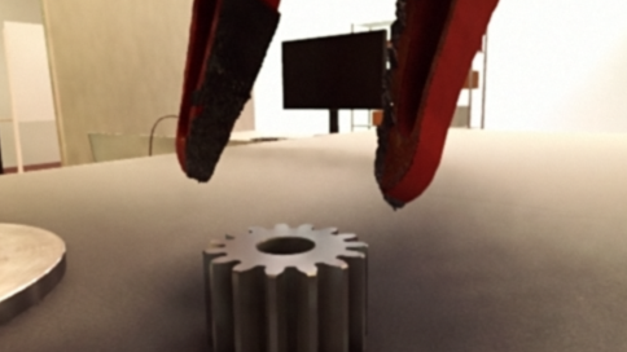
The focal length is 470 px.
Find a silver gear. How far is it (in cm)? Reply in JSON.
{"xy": [303, 304], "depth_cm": 10.5}
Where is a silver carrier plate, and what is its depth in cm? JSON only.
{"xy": [11, 277], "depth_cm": 15.1}
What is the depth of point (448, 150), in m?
0.529
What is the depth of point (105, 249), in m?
0.204
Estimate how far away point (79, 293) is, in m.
0.158
